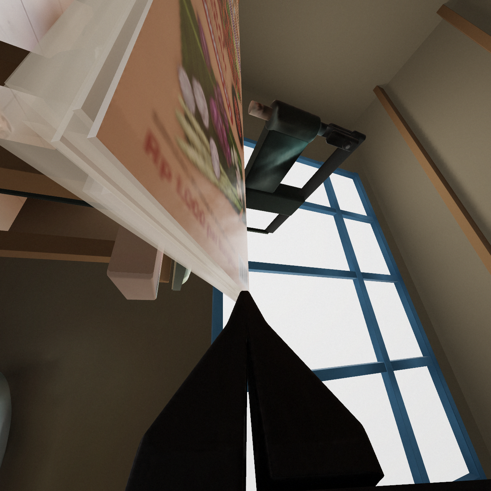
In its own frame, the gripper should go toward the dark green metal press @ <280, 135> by 6.7 centimeters right and 8.0 centimeters up.
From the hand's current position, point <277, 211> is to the right.
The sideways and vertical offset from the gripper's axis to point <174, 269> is 13.3 centimeters left and 15.4 centimeters down.
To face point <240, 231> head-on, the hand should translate 0.2 centimeters left and 2.8 centimeters up.
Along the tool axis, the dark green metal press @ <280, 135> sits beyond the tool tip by 27.0 centimeters.
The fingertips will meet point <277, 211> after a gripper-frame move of 9.3 centimeters right, 8.6 centimeters down and 37.8 centimeters forward.
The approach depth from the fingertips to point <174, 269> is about 23.7 centimeters.
